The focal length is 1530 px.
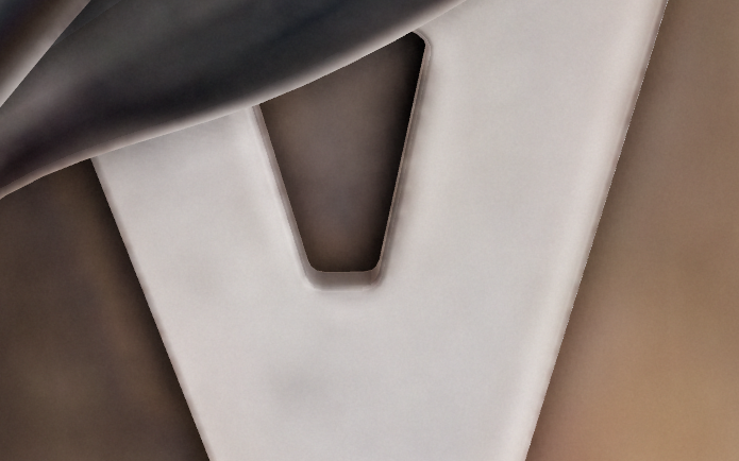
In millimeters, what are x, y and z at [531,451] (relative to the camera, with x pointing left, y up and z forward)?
(-12, -17, 114)

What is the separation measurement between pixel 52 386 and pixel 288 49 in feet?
0.152

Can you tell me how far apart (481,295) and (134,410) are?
0.028m

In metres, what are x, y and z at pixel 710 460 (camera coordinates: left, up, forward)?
(-0.025, -0.017, 0.114)

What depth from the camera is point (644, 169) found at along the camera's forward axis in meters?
0.106

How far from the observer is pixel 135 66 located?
7.5 centimetres

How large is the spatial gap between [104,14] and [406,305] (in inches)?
1.48

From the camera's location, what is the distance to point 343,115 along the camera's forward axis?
0.105 m

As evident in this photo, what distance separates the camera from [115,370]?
11.2 centimetres

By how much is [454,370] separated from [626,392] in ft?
0.047

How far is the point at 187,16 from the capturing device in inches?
2.90

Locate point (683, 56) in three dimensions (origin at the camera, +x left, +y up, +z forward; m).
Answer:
(-0.021, 0.012, 0.103)

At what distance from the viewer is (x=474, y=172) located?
3.98 inches

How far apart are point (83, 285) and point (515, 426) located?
32 mm

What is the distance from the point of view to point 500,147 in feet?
0.330

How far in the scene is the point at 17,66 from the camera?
0.181 feet

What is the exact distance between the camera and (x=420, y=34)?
0.098 meters

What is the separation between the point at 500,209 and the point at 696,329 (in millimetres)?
19
